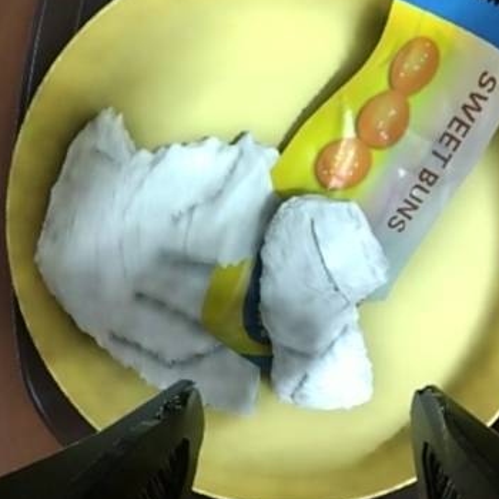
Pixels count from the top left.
how far to strafe and how far to raise or lower to aim at the larger white tissue @ [120, 227]
Answer: left: 64 mm; up: 20 mm
Give the horizontal offset in the image from the fingertips to the small crumpled white tissue @ [342, 253].
Answer: right: 7 mm
Lateral offset, tool tip to the spot at pixel [408, 20]?
Answer: right: 24 mm
How far in the gripper's pointing direction does the small crumpled white tissue @ [342, 253] lie beyond the fingertips?
Answer: 39 mm
wrist view, how much up or down to line the jaws with the small crumpled white tissue @ [342, 253]?
Answer: up: 19 mm
Approach-axis distance from fingertips to the larger white tissue @ [120, 227], please.
Answer: 53 mm
